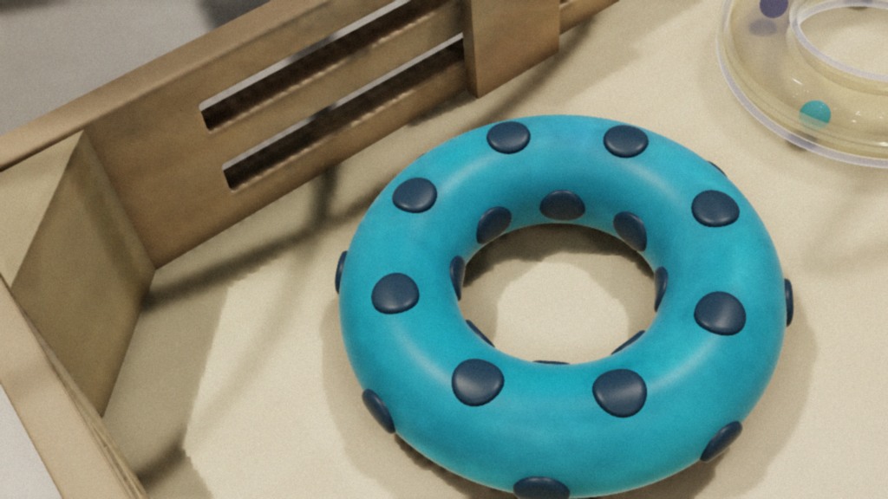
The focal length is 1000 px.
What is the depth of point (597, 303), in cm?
23.4
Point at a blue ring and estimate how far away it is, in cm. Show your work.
Pixel: (404, 376)
Edges: (375, 199), (750, 413)
Size in the image = sqrt((750 - 375)^2 + (413 - 199)^2) = 432 px
Actual size ≈ 9.2 cm
Distance from the camera = focal length * actual size / size in the image = 1000 * 9.2 / 432 = 21.3 cm
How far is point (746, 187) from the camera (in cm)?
25.3
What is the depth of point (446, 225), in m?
0.222
